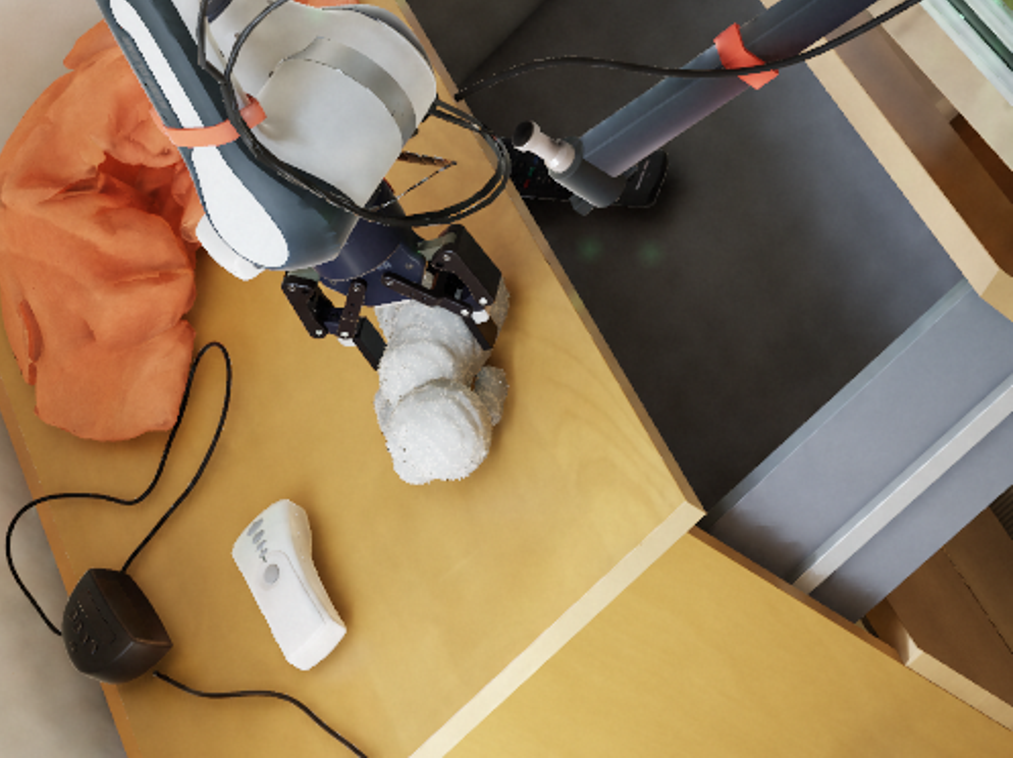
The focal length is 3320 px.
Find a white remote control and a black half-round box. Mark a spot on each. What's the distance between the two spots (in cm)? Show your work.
White remote control: pixel (296, 589), depth ≈ 234.2 cm
Black half-round box: pixel (104, 612), depth ≈ 246.1 cm
Offset across the image ≈ 14.7 cm
Depth offset = 246.1 - 234.2 = 11.9 cm
Total distance = √(offset across the image² + depth offset²) = √(14.7² + 11.9²) = 18.9 cm
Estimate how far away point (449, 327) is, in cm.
231.4
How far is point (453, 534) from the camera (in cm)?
230.3
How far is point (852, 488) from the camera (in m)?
2.261
